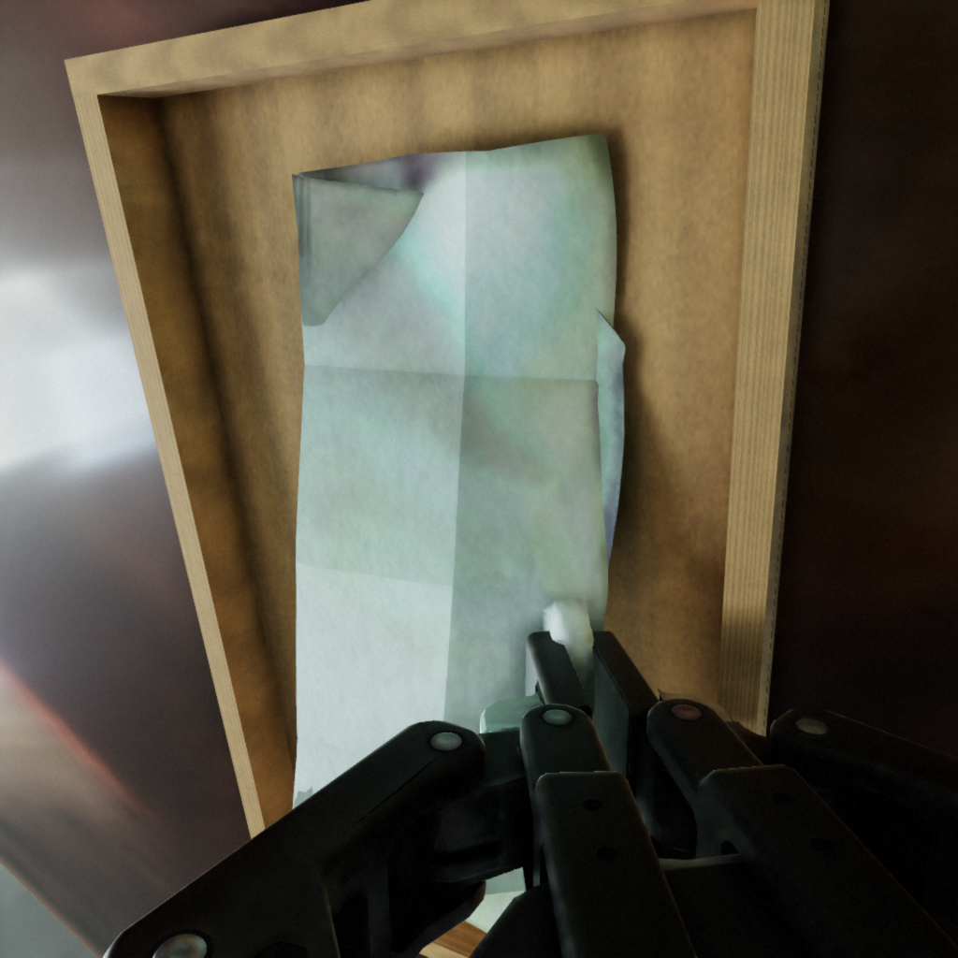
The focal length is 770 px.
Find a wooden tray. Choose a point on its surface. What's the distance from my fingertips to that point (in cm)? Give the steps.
Where the fingertips would meet: pixel (566, 673), depth ≈ 17.0 cm
Wooden tray: pixel (133, 159), depth ≈ 18.6 cm
Forward = object depth − fingertip depth = 18.6 − 17.0 = 1.6 cm
Right of the fingertips ≈ -10.3 cm
Down from the fingertips ≈ -12.0 cm
Total distance = √(forward² + right² + down²) = √(1.6² + (-10.3)² + (-12.0)²) = 15.9 cm
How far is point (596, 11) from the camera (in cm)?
12.4
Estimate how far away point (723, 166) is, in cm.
14.0
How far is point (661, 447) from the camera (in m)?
0.165
